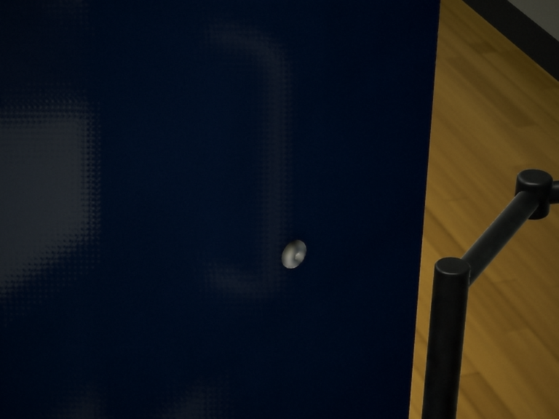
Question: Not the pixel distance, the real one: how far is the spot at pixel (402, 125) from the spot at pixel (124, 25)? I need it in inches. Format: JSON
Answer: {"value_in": 4.2}

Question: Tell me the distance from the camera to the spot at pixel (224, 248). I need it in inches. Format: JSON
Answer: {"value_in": 17.0}

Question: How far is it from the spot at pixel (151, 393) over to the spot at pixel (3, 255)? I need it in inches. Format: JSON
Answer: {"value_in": 2.8}

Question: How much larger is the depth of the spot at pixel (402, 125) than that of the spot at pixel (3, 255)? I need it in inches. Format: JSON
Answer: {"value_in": 2.9}

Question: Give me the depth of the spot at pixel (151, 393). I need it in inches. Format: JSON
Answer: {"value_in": 17.2}

